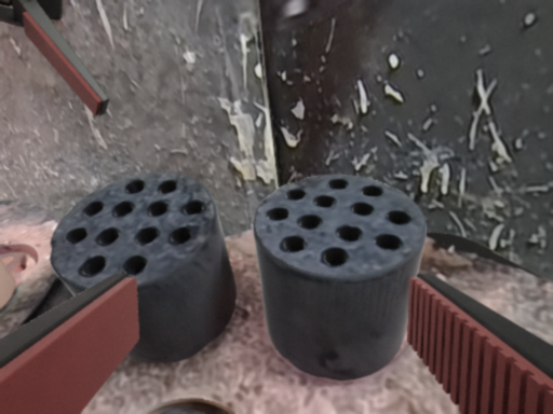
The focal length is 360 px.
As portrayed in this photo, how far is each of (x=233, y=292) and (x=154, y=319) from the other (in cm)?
7.3

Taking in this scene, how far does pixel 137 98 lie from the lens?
0.450m

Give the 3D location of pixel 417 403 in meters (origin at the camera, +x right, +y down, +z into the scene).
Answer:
(0.083, 0.116, 0.208)

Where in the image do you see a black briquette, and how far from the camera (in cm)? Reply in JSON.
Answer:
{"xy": [351, 298], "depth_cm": 17.8}

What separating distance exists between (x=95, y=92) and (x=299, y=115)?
224 millimetres

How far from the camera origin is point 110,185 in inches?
9.75

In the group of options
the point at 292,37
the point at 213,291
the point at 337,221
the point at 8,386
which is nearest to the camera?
the point at 8,386

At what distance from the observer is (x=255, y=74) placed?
379mm

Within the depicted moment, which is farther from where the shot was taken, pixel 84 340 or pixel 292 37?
pixel 292 37

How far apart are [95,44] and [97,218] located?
31.0cm

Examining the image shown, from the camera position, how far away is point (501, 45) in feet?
0.938

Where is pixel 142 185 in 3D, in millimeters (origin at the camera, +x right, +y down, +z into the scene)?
(-96, -15, 253)

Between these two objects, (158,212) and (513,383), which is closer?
(513,383)

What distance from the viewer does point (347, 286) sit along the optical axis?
17.3cm

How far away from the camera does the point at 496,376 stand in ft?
0.223

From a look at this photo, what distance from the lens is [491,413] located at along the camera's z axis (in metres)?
0.071

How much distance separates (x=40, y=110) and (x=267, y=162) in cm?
36.1

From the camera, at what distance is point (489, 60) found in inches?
11.60
